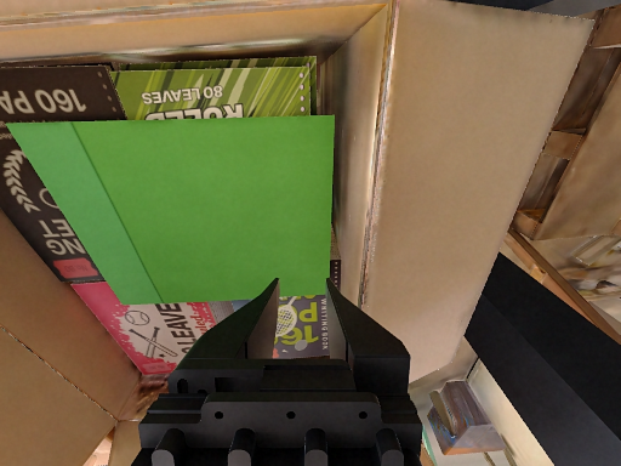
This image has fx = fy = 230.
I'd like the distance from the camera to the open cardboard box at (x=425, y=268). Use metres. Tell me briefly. It's about 0.219 m away.
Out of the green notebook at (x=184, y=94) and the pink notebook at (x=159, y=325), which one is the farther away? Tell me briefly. The farther one is the pink notebook.
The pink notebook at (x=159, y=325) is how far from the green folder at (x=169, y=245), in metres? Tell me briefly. Roughly 0.145 m.
